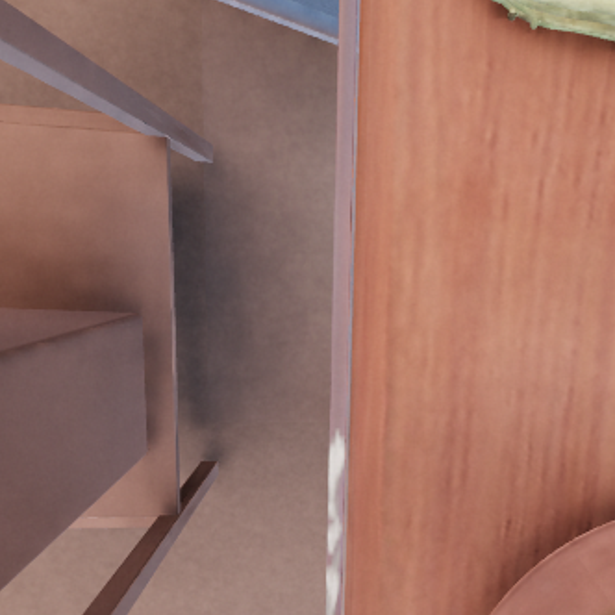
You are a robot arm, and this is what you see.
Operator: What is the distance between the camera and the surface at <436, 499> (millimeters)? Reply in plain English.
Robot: Its depth is about 118 millimeters.
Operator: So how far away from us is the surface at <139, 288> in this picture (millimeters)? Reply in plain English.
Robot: It's about 685 millimeters away.
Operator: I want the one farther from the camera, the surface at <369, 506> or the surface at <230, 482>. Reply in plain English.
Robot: I think the surface at <230, 482>.
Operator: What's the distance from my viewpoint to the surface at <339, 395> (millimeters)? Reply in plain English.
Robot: I'd say 106 millimeters.
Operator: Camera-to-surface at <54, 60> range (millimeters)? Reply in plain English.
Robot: Approximately 444 millimeters.
